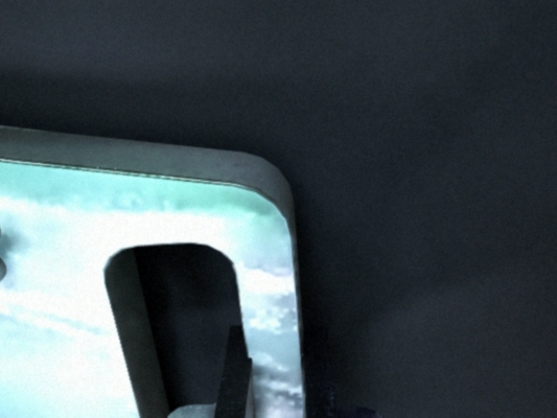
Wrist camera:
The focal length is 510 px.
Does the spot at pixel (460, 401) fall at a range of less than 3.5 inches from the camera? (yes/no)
No
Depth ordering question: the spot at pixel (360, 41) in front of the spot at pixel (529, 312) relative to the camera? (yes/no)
Yes
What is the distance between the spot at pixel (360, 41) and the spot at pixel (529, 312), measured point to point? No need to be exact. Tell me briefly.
Roughly 4 inches.
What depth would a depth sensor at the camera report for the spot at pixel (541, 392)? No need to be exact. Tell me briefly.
Looks like 7 inches.
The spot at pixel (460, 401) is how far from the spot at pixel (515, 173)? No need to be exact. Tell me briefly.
~3 inches
